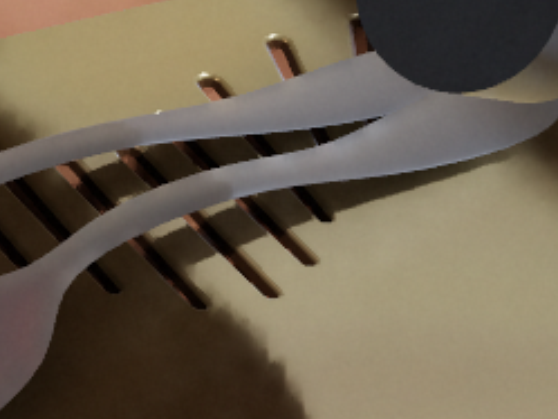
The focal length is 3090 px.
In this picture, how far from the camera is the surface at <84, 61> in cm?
About 50.8 centimetres

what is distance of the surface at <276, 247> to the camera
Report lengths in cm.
About 46.6 centimetres

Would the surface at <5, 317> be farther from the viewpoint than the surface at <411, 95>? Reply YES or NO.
NO

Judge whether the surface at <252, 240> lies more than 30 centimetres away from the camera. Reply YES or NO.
YES

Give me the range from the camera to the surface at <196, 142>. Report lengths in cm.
About 49.1 centimetres

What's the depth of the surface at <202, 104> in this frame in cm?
About 48.7 centimetres

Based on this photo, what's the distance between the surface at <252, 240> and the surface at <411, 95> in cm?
About 4.9 centimetres

